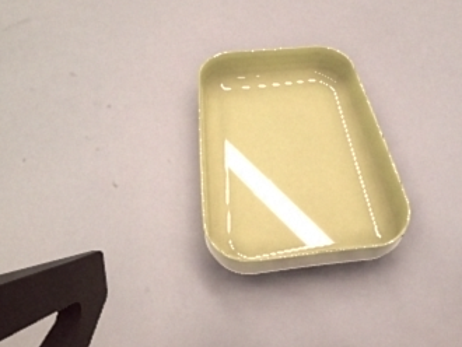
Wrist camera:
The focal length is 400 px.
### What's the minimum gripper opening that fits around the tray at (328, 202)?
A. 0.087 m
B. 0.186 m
A

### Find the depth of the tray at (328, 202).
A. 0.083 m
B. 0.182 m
B

